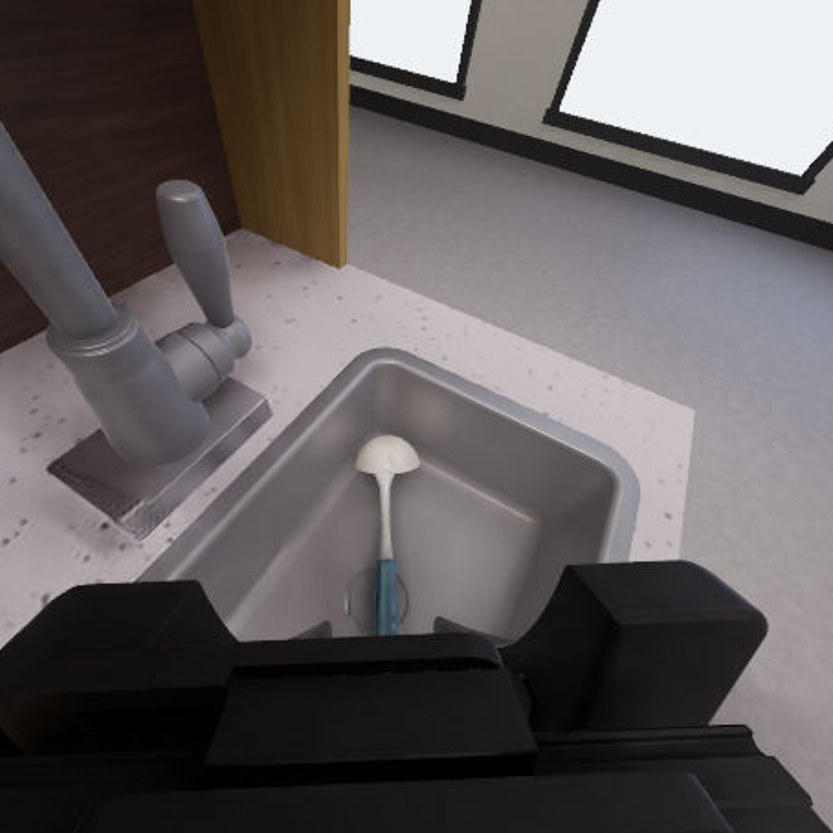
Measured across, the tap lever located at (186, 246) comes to 0.021 metres.
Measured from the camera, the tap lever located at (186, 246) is 0.133 metres away.
